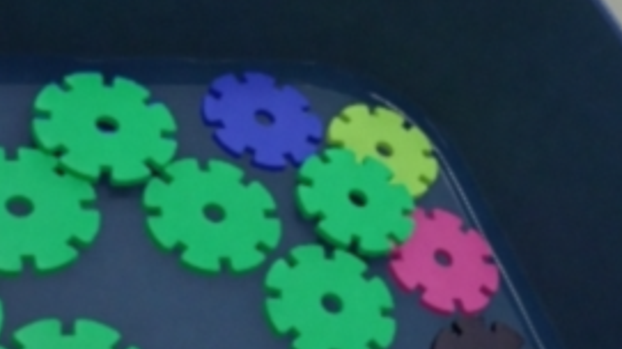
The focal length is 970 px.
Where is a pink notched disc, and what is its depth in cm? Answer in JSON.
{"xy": [464, 262], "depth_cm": 25.5}
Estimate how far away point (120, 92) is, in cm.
23.4
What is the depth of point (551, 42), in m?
0.26
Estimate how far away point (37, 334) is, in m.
0.19
